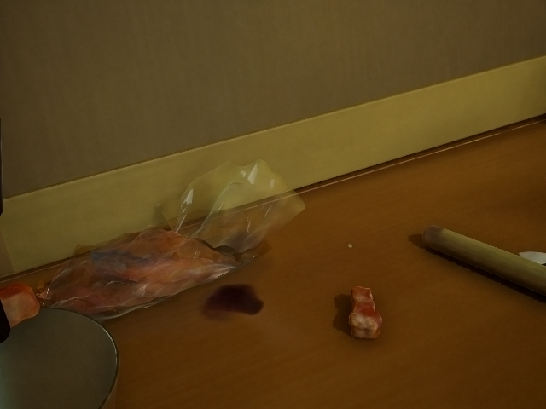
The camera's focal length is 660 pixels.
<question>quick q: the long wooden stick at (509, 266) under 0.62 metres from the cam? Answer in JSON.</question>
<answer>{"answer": true}</answer>
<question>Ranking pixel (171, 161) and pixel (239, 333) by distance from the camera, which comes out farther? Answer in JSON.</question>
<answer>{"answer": "pixel (171, 161)"}</answer>
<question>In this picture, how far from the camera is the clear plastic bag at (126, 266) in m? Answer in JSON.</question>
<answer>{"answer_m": 0.307}</answer>
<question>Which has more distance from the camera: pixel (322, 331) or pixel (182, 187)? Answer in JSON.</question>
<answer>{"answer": "pixel (182, 187)"}</answer>
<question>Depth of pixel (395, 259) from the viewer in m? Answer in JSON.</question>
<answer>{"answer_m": 0.316}</answer>
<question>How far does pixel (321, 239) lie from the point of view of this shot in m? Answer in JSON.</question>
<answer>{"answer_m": 0.341}</answer>
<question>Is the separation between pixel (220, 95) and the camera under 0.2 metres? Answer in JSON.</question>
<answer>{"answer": false}</answer>
